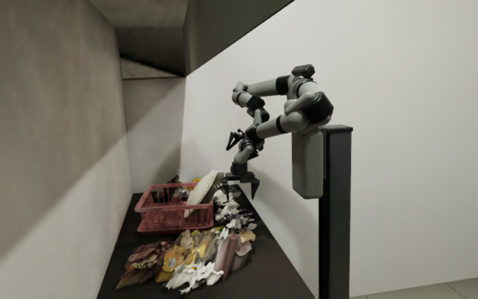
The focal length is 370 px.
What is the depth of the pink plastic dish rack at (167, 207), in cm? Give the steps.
True span ~ 30.8 cm
Edge pixels: (134, 208), (212, 203)
Apparent span = sqrt((212 - 134)**2 + (208 - 203)**2) = 78 px
Depth = focal length * true span / apparent span = 370 * 30.8 / 78 = 146.1 cm
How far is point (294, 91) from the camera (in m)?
1.36
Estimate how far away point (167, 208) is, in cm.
146.0
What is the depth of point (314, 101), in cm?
110.7
